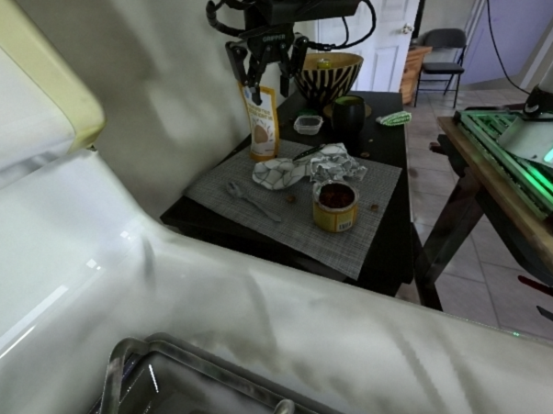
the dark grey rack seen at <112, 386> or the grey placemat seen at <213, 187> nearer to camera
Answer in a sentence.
Weighing the dark grey rack seen at <112, 386> against the grey placemat seen at <213, 187> for camera distance, the nearer is the dark grey rack.
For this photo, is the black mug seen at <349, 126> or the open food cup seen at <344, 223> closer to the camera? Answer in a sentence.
Between the black mug seen at <349, 126> and the open food cup seen at <344, 223>, the one closer to the camera is the open food cup.
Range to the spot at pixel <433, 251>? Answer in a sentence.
From where the picture was taken, the spot at pixel <433, 251> is about 0.771 m away.
